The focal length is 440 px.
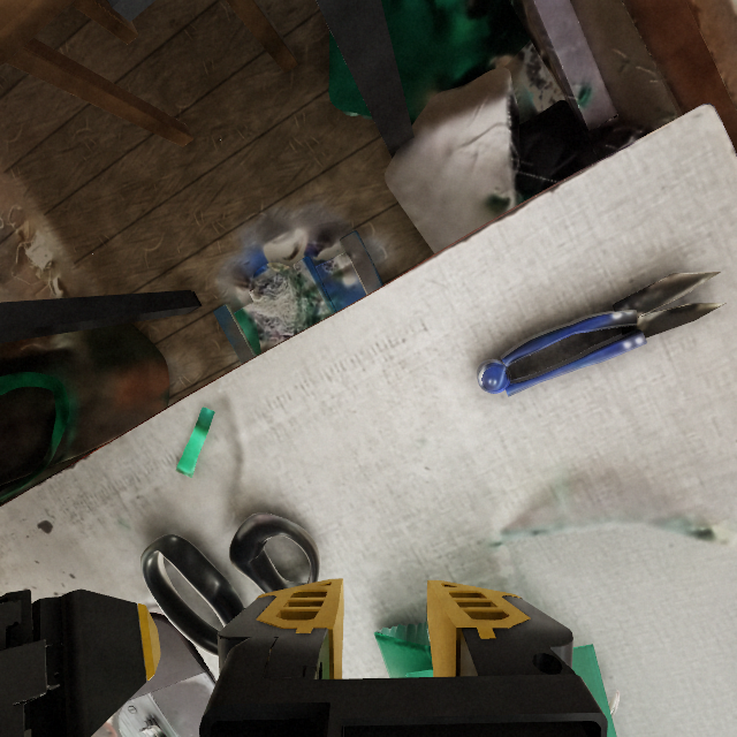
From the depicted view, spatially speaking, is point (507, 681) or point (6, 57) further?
point (6, 57)

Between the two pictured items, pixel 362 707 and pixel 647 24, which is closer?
pixel 362 707

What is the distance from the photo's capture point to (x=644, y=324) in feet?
0.649

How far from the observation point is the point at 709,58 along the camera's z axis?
0.474 metres

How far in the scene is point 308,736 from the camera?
0.264 ft

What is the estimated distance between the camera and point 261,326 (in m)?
0.984

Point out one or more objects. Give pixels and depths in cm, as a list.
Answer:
- small green strip (204, 425): 25.3 cm
- blue thread snips (636, 320): 19.3 cm
- large dark tailor scissors (172, 607): 27.2 cm

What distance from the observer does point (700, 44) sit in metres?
0.475

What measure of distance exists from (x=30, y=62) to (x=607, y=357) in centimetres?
80.7

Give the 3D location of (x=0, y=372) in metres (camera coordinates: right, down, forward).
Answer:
(-0.613, 0.007, 0.728)

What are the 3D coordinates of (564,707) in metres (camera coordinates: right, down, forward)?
(0.034, 0.059, 0.075)

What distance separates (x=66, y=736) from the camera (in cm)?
17.9

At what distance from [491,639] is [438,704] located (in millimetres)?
27

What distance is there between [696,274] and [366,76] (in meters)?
0.356

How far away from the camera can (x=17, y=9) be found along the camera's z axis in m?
0.517

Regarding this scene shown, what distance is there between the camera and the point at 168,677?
0.995 ft

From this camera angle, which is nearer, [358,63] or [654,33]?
[358,63]

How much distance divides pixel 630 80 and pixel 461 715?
728mm
